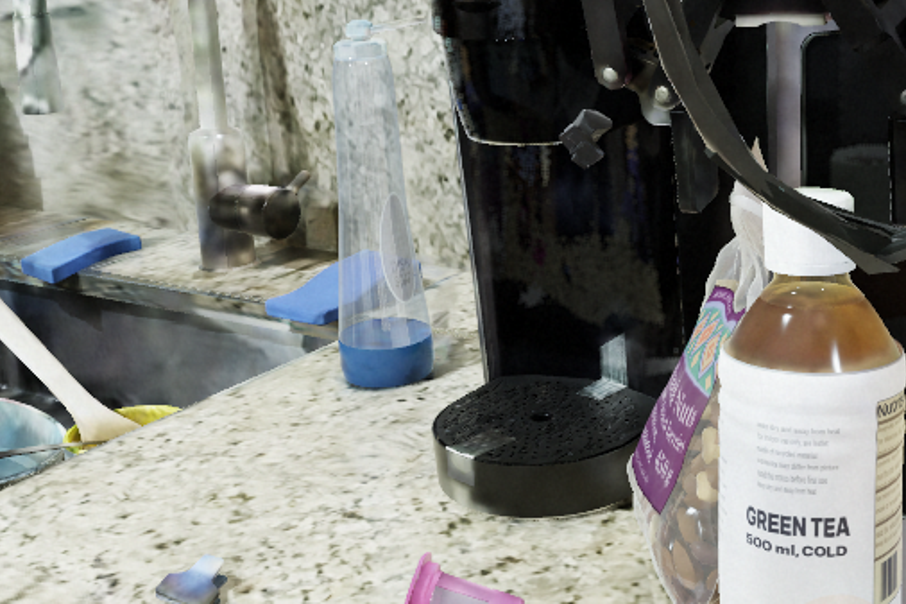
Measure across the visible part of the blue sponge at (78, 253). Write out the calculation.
Physical size ~ 10.6 cm
Opposite edges: (27, 274), (130, 233)
Size in the image = sqrt((130 - 27)**2 + (274 - 233)**2) = 111 px
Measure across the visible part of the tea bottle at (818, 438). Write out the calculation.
Physical size ~ 6.2 cm
Opposite edges: (720, 438), (903, 438)
Size in the image = 903 - 720 = 183 px
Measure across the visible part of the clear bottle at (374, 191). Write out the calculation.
Physical size ~ 21.2 cm
Opposite edges: (364, 59), (389, 386)
Size in the image = sqrt((389 - 364)**2 + (386 - 59)**2) = 328 px
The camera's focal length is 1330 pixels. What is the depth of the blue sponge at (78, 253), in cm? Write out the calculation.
Distance = focal length * physical size / size in the image = 1330 * 10.6 / 111 = 127.0 cm
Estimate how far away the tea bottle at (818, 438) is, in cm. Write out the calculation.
Distance = focal length * physical size / size in the image = 1330 * 6.2 / 183 = 45.1 cm
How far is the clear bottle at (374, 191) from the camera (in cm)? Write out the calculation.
Distance = focal length * physical size / size in the image = 1330 * 21.2 / 328 = 86.0 cm
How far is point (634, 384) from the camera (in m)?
0.773
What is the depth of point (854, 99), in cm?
47.0
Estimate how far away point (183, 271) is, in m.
1.187
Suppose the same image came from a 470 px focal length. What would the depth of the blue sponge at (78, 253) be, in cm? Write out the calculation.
Distance = focal length * physical size / size in the image = 470 * 10.6 / 111 = 44.9 cm
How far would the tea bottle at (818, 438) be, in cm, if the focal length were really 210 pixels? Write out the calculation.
Distance = focal length * physical size / size in the image = 210 * 6.2 / 183 = 7.1 cm
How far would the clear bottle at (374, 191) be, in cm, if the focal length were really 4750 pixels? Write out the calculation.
Distance = focal length * physical size / size in the image = 4750 * 21.2 / 328 = 307.0 cm
